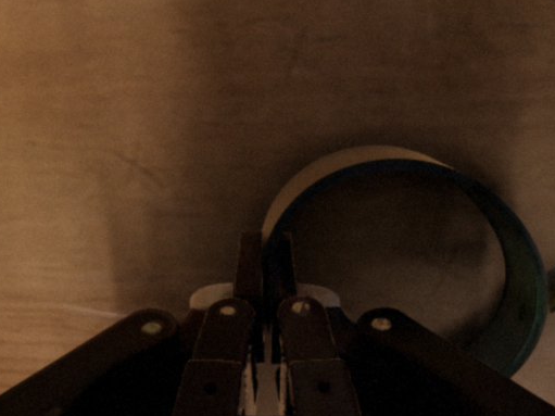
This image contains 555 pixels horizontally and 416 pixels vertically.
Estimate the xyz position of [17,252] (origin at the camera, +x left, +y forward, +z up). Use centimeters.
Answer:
(9.9, 20.6, -1.7)

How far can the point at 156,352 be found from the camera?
4.76 inches

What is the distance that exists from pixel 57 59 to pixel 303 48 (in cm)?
8.3

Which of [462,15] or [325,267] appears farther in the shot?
[325,267]

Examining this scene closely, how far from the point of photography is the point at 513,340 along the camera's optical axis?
16.6 centimetres

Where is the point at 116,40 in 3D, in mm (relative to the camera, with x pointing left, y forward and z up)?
(53, 176, 55)

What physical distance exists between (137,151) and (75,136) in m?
0.023

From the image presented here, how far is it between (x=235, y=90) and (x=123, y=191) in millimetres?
55

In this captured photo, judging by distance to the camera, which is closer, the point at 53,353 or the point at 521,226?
the point at 521,226

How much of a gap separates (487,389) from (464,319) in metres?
0.082

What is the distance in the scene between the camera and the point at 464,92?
166 mm

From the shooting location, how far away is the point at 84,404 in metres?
0.108

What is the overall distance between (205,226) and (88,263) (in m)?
0.049

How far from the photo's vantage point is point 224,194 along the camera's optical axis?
0.613ft

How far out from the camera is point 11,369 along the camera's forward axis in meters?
0.223

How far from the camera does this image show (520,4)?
15.7 centimetres

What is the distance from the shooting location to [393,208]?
0.590 ft

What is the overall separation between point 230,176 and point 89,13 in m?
0.070

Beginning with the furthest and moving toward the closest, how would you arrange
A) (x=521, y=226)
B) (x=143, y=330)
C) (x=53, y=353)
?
(x=53, y=353)
(x=521, y=226)
(x=143, y=330)

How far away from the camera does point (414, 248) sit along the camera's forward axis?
183mm

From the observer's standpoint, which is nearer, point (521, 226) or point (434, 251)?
point (521, 226)

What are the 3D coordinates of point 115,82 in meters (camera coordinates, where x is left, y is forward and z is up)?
(0.054, 0.180, 0.042)

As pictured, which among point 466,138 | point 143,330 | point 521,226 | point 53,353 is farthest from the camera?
point 53,353
